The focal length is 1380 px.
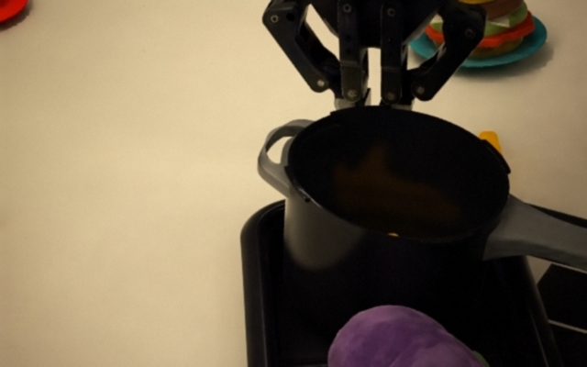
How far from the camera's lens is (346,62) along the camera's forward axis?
799mm

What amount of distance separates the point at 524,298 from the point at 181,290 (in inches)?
7.51

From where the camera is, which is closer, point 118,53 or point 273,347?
point 273,347

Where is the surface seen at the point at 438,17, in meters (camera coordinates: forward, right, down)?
(0.981, 0.103, -0.117)

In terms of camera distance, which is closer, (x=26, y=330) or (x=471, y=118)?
(x=26, y=330)

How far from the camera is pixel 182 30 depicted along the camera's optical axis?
104.0cm

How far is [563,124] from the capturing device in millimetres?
916

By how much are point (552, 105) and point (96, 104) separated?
1.020 ft

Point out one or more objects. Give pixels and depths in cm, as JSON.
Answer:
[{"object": "black saucepan", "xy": [345, 158], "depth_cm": 76.2}, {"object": "tomato slice", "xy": [510, 36], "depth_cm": 97.0}]

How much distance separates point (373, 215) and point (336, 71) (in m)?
0.092

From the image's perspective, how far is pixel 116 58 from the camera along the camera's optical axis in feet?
3.296

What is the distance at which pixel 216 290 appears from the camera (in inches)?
30.32

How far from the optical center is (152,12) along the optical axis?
1068 mm

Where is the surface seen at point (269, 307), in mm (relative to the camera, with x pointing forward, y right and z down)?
(708, -12, 64)

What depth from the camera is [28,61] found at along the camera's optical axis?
100.3 cm

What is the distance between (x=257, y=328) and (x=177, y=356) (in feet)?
0.183

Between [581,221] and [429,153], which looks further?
[581,221]

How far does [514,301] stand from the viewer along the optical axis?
71.7 cm
